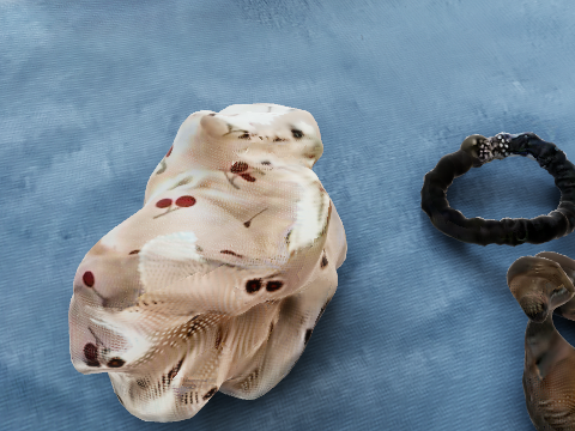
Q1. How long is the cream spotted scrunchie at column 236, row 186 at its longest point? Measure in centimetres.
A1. 8.5 cm

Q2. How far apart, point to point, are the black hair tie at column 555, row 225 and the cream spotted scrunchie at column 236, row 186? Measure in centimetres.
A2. 11.4 cm

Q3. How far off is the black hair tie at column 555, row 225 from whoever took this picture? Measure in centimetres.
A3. 19.7 cm

